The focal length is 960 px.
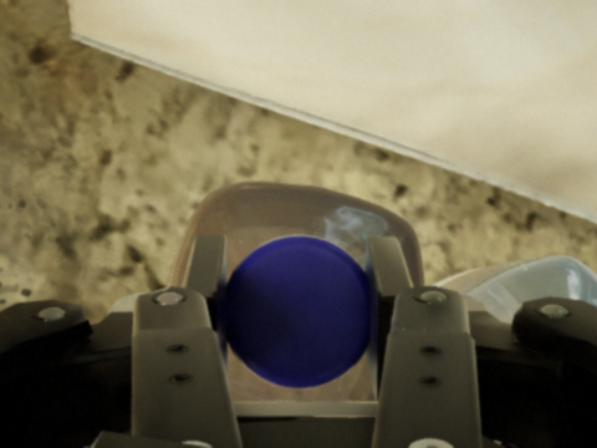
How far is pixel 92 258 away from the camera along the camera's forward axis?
15.80 inches

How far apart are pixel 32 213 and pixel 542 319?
0.975 feet

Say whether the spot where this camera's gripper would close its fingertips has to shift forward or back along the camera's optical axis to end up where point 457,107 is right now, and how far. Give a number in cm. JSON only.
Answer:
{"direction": "forward", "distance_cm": 12.9}

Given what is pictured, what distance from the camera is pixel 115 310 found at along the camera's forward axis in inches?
6.41

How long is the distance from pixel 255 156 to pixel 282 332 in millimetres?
234

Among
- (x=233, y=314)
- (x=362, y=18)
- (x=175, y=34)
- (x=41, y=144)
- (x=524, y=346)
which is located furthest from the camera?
(x=41, y=144)

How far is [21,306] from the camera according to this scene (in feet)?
0.495

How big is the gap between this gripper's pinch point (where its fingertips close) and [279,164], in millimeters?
209

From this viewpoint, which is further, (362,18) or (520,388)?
(362,18)

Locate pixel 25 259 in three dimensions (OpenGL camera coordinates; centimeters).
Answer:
(-11.4, -1.5, -40.0)

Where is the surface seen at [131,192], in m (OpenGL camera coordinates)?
(-0.071, 0.013, -0.404)

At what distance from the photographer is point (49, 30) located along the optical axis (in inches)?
16.13

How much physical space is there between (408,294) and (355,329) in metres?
0.026

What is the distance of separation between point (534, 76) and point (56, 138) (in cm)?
20.4

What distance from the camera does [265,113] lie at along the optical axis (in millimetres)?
409

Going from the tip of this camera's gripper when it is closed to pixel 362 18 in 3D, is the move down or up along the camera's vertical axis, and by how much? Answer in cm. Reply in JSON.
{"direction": "up", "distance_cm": 7.1}

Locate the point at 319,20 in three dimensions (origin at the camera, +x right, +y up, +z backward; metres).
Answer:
(0.006, 0.059, -0.279)

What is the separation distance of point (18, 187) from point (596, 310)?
0.303 m

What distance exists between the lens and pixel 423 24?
0.276m

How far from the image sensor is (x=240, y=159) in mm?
407

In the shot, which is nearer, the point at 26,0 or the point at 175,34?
the point at 175,34

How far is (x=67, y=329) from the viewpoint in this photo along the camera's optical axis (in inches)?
5.65

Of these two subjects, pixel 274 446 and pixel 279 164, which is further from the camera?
pixel 279 164

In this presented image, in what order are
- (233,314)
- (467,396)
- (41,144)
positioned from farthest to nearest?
(41,144) > (233,314) > (467,396)

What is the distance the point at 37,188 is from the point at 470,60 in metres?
0.198

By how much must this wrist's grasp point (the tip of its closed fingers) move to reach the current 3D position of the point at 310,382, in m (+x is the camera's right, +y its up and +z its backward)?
(0.002, -0.017, 0.023)

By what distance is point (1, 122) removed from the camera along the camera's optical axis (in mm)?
405
